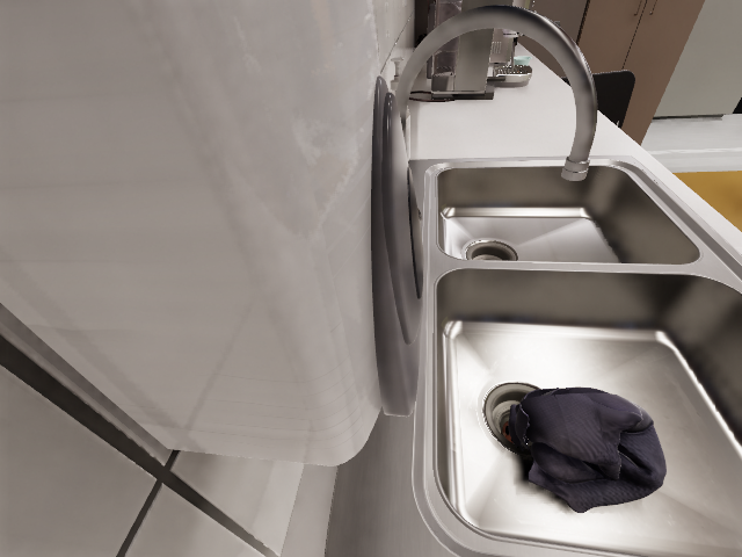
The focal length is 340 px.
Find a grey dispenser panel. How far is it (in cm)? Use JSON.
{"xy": [406, 286], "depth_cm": 11.8}
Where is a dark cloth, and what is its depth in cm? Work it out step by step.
Pixel: (588, 436)
Edge pixels: (533, 457), (655, 429)
Size in the image = √((655 - 533)² + (457 - 429)²) = 125 px
Actual size ≈ 14.9 cm
Distance = focal length · actual size / size in the image = 340 · 14.9 / 125 = 40.5 cm
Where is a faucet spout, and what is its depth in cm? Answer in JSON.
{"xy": [577, 171], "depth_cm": 33.6}
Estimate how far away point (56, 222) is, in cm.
6.8
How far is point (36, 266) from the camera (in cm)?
7.8
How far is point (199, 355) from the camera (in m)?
0.095
